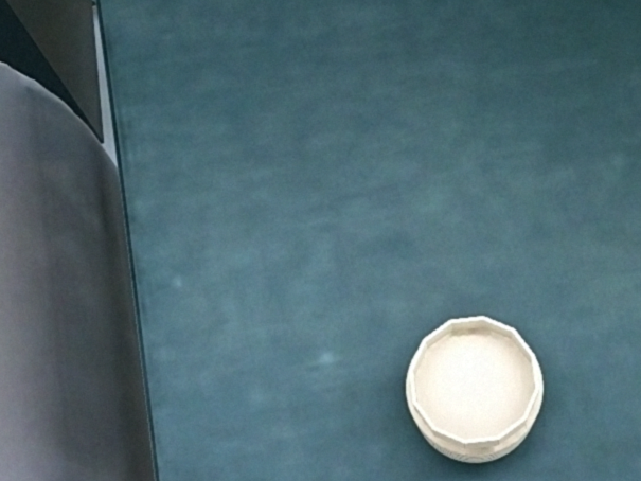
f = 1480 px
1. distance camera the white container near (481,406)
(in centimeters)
about 54.6 cm
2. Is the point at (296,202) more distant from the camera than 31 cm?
yes
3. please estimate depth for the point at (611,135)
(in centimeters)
about 60.7 cm
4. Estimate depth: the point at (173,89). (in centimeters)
about 63.3 cm
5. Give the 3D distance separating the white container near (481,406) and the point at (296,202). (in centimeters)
about 12.3 cm
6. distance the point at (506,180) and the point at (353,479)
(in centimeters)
about 13.7 cm
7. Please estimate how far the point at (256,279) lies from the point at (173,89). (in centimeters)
about 9.2 cm
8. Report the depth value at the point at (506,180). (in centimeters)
about 60.6 cm
